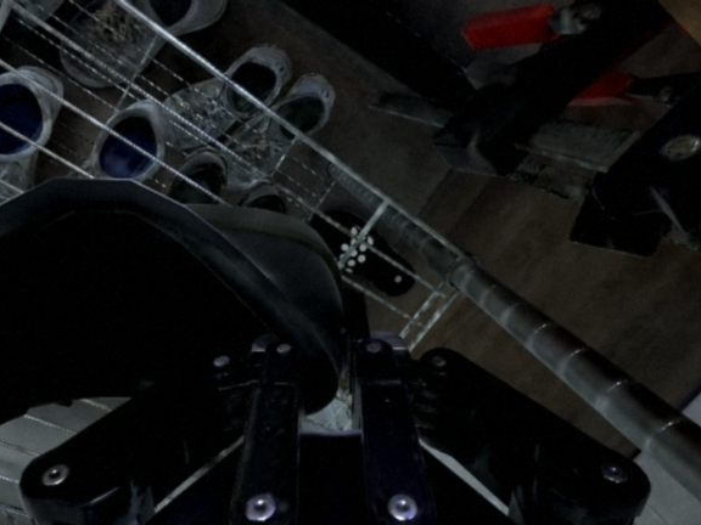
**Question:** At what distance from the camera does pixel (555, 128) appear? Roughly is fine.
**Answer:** Close to 0.19 metres.

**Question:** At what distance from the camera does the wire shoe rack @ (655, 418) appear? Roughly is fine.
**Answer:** Close to 0.19 metres.

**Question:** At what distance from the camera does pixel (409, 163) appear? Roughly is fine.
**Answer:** Close to 0.91 metres.

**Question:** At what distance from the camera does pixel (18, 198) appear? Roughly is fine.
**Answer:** Close to 0.12 metres.

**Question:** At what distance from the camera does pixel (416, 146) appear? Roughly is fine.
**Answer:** Close to 0.91 metres.

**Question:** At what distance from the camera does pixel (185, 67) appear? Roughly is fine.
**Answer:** Close to 0.74 metres.

